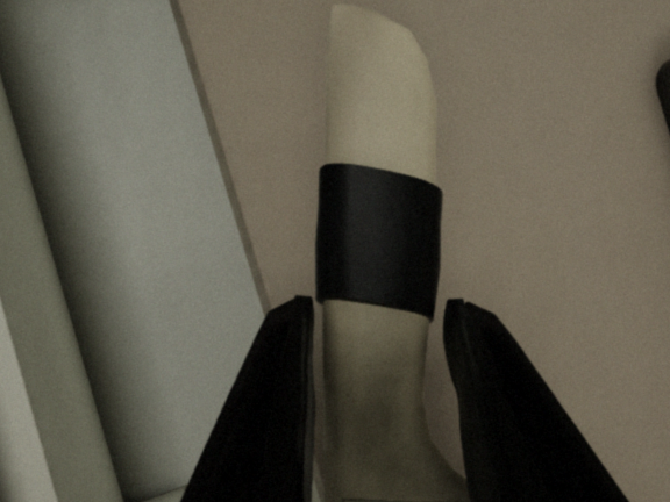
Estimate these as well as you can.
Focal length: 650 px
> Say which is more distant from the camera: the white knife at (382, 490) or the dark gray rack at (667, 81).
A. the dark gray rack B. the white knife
A.
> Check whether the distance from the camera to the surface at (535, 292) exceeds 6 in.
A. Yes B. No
A.
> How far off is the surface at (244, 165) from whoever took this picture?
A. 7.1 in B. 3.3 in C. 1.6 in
A.
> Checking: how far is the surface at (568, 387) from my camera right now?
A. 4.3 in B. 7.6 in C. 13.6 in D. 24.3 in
B.
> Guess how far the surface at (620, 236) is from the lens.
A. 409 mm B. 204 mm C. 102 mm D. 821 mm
B.
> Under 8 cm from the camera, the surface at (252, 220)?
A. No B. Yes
A.
